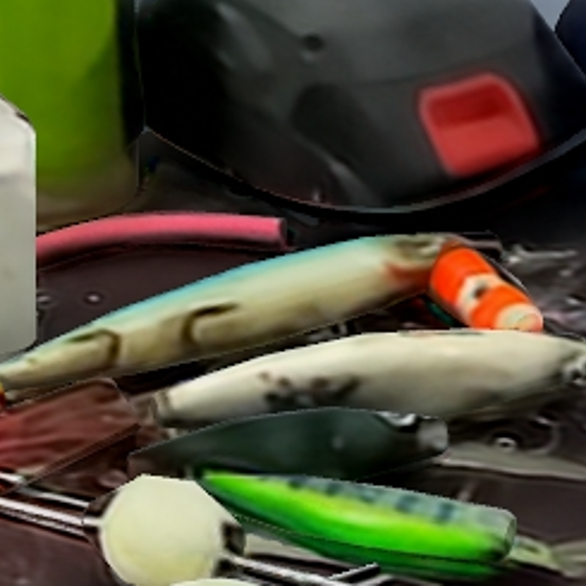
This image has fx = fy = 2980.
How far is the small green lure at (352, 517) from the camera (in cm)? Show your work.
Actual size: about 1.3 cm
Edge pixels: (349, 545), (358, 483)
Size in pixels = sqrt((358 - 349)^2 + (545 - 483)^2) = 63 px
Distance = focal length * actual size / size in pixels = 2980 * 1.3 / 63 = 61.5 cm
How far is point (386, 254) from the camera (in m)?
0.712
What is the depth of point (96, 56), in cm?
76.0
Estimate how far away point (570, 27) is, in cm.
80.3
